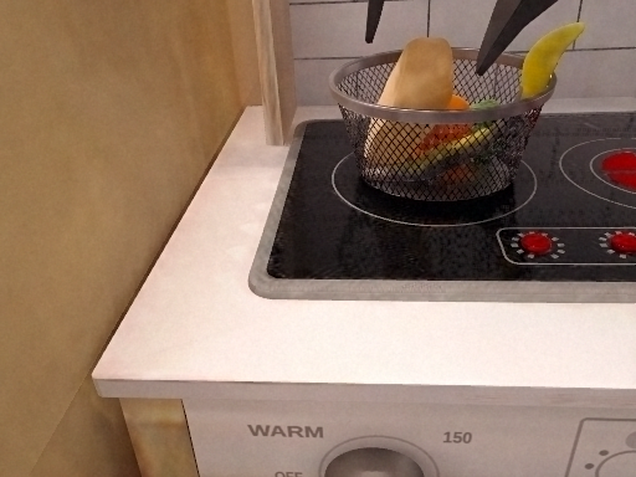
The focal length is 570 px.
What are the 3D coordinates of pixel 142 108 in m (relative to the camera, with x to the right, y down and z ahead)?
(-0.076, -0.056, 0.245)

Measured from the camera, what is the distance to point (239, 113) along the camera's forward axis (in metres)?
0.422

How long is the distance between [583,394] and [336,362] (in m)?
0.081

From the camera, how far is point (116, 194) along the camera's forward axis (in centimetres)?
22.0

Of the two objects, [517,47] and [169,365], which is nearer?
[169,365]

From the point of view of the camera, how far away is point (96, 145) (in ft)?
0.671

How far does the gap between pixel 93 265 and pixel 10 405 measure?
59 millimetres

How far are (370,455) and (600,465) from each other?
8.5cm

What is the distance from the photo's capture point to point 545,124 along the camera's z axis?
0.356 meters

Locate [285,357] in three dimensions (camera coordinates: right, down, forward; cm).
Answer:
(-1.2, 4.2, 19.9)

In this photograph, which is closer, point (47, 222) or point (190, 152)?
point (47, 222)

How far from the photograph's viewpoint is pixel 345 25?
39.1 centimetres

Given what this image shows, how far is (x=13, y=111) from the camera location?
6.19 inches

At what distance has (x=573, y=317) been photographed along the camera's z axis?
20.8cm

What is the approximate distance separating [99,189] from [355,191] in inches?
5.18

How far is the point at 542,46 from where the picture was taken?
0.850 feet

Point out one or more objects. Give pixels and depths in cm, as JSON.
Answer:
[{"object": "wire mesh basket", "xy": [457, 180], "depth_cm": 29.0}]

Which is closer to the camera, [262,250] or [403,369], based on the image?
[403,369]
